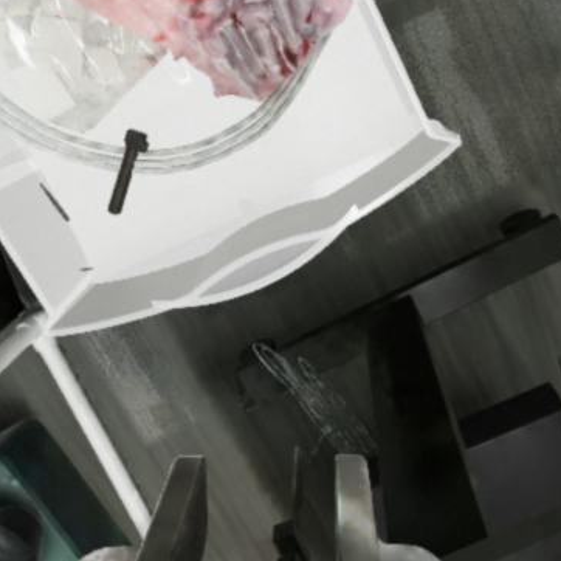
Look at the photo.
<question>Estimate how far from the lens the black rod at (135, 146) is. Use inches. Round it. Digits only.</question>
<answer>10</answer>
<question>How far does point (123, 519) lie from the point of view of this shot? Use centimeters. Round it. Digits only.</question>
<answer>144</answer>
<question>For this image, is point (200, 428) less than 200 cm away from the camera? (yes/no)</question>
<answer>yes</answer>
